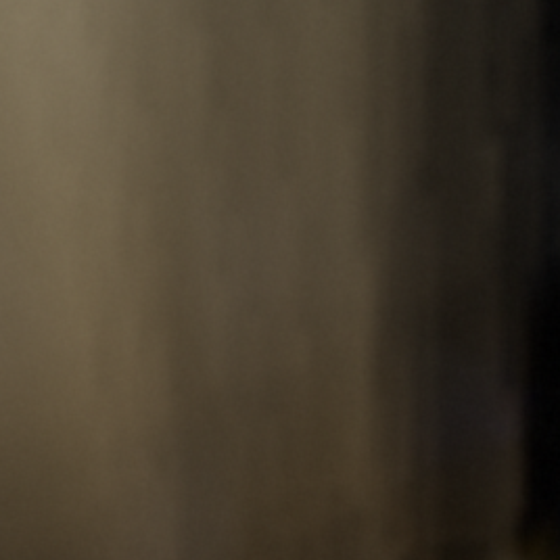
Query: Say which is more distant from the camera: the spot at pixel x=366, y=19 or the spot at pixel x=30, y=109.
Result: the spot at pixel x=366, y=19
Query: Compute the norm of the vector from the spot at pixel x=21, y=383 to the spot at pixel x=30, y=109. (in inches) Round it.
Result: 4 in
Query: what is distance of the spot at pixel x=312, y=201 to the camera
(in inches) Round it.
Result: 16 in
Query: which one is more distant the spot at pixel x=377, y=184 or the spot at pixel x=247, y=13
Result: the spot at pixel x=377, y=184
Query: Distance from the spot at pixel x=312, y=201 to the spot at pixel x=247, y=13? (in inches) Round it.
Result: 3 in
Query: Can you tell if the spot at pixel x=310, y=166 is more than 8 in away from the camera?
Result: yes
